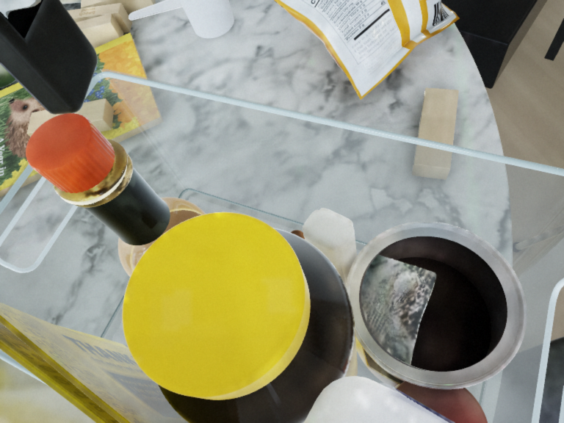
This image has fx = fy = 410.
**How much distance separates the camera from the point at x=320, y=81?
a. 17.6 centimetres b. 77.6 centimetres c. 37.0 centimetres**
c

**Report the depth value at the point at x=333, y=37.
a. 31.5 centimetres b. 49.4 centimetres**
a

**Distance of the small container near x=417, y=314 from the lens?
a. 47.0 centimetres b. 9.8 centimetres c. 21.5 centimetres**
c

**So how far away from us is the point at x=453, y=320 in this picture?
a. 23.6 centimetres b. 7.8 centimetres c. 13.6 centimetres**
a

**the depth at the point at x=4, y=142?
a. 22.6 centimetres b. 7.6 centimetres c. 39.0 centimetres d. 13.1 centimetres**
c

